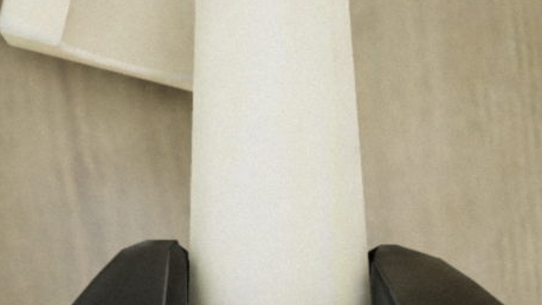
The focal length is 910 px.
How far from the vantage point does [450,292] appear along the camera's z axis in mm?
130

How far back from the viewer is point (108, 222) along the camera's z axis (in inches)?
9.43

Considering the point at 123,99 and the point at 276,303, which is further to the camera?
the point at 123,99

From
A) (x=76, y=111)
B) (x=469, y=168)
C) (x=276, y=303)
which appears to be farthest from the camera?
(x=469, y=168)

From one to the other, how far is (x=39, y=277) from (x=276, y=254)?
0.12m

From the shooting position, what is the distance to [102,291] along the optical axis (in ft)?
0.42

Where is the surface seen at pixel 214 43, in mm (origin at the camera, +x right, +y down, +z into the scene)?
(-10, -19, 159)

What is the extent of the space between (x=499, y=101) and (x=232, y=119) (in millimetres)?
134

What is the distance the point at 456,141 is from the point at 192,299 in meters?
0.14

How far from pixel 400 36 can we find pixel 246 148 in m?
0.12

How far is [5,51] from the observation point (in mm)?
233

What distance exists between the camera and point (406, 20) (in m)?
0.26

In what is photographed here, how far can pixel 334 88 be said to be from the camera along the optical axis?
0.15 m

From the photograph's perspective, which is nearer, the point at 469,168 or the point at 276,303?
the point at 276,303

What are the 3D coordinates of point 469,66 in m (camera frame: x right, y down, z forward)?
(0.056, -0.024, 0.260)

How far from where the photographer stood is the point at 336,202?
0.469 ft

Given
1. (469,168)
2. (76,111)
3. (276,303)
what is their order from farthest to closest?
(469,168), (76,111), (276,303)

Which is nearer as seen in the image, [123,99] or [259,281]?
[259,281]

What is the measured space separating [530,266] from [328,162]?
0.14 metres

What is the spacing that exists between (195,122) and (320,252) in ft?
0.12

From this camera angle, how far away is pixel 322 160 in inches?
5.72

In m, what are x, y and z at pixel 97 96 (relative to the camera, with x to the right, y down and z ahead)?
(-0.046, -0.015, 0.238)

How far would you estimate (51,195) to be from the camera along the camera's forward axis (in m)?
0.24
